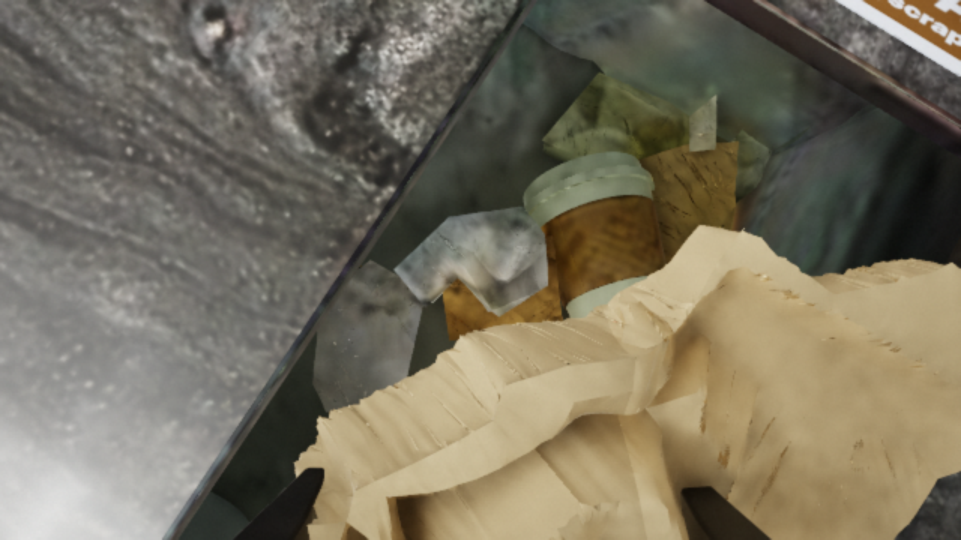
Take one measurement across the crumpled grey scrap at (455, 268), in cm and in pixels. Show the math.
Physical size: about 8.8 cm
Opposite edges: (399, 277), (546, 256)
Size in pixels = sqrt((546 - 399)^2 + (277 - 256)^2) = 148 px
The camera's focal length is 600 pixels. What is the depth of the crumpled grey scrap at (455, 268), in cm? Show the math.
Depth = focal length * physical size / size in pixels = 600 * 8.8 / 148 = 35.7 cm
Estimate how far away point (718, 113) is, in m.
0.443
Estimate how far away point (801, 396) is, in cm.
11.0
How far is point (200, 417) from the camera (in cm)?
15.5
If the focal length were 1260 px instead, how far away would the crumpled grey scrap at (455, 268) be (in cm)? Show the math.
Depth = focal length * physical size / size in pixels = 1260 * 8.8 / 148 = 74.9 cm
